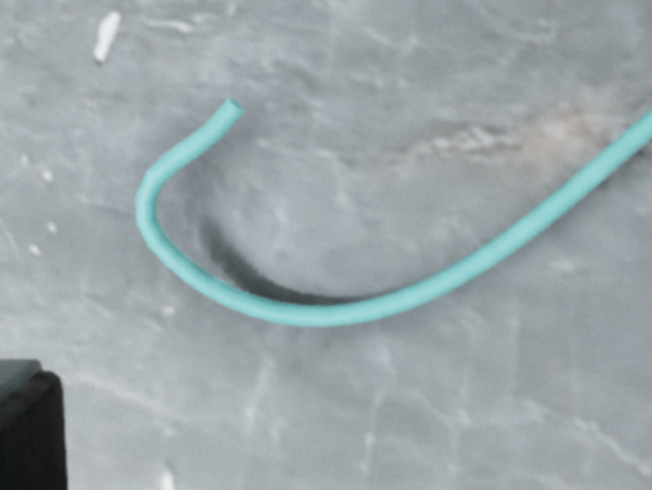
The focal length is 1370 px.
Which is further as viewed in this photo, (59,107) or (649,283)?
(59,107)

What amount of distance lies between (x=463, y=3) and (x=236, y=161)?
48 millimetres

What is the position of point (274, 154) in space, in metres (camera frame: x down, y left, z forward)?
(-0.016, 0.009, 0.240)

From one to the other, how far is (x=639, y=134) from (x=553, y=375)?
4.1 cm

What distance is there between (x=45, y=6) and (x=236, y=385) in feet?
0.26

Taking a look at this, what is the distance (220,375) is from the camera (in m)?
0.24

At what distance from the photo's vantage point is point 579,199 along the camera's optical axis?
22.4cm

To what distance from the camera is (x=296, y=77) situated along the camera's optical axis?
23.9 cm

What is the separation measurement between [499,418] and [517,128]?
4.8cm

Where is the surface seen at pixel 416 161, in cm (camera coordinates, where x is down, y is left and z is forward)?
(-1.4, -1.5, 23.4)

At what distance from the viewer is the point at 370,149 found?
0.774ft

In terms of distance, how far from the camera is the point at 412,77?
0.768 ft

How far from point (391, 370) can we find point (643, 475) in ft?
0.14

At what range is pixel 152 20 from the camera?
24.6 cm

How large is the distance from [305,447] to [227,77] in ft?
0.22

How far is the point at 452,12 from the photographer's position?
232 mm

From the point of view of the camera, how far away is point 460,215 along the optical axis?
9.13 inches

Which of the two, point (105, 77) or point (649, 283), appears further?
point (105, 77)

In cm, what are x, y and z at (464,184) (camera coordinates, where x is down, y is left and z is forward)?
(-1.0, -2.3, 23.2)

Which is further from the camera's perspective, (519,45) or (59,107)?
(59,107)

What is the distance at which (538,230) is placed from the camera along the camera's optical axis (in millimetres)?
225
